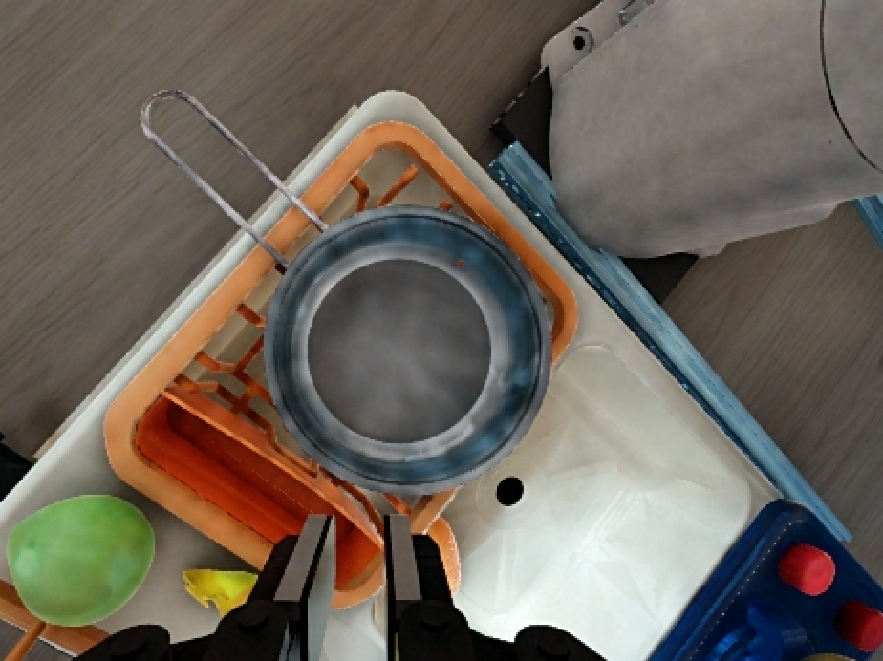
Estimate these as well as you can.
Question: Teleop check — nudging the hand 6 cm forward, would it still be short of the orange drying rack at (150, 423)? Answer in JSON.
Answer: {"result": false}

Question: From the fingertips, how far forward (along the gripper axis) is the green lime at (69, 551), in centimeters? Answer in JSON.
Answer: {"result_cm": 0.6}

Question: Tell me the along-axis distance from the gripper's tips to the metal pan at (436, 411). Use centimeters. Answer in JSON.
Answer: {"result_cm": 6.5}

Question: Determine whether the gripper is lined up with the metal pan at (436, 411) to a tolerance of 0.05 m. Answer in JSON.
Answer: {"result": true}

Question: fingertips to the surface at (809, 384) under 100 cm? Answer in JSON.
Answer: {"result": true}

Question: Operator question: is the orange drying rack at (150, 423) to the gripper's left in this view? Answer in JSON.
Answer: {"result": true}

